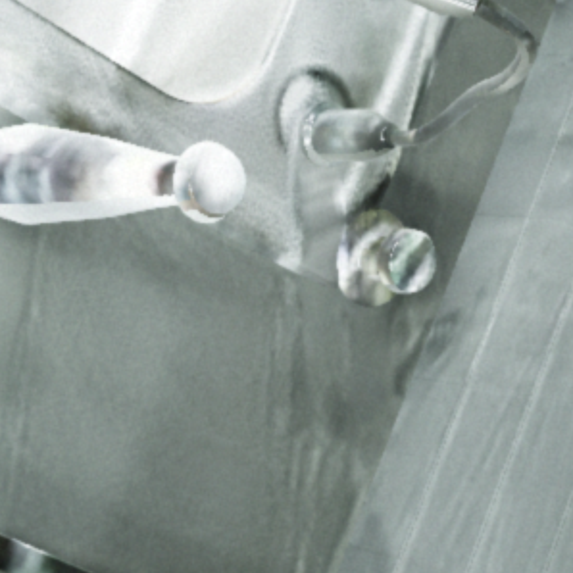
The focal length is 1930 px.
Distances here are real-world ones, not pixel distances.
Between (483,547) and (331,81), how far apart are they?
248 millimetres

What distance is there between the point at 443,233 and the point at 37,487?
27.6cm

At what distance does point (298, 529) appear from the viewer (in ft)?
3.285

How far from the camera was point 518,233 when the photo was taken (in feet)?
3.379

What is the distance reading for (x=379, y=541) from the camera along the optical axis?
100.7 cm

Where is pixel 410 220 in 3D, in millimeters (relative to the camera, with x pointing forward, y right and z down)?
(1033, 66, -35)

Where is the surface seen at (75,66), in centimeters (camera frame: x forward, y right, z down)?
(90.0, -9.8, -10.2)

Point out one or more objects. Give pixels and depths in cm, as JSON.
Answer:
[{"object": "soap dispenser", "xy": [79, 172], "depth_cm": 80.0}]

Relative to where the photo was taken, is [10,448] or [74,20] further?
[74,20]

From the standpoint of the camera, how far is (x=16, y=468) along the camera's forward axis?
89.6 cm

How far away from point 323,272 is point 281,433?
0.281 ft

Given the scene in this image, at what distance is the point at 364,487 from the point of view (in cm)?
102.6

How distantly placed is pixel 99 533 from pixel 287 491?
0.376 ft

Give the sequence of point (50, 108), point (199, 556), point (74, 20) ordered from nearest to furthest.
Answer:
1. point (50, 108)
2. point (199, 556)
3. point (74, 20)

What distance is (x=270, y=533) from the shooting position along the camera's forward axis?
38.97 inches

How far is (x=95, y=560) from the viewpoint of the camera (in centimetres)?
92.6

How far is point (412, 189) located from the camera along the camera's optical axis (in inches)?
40.63

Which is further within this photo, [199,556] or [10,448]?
[199,556]
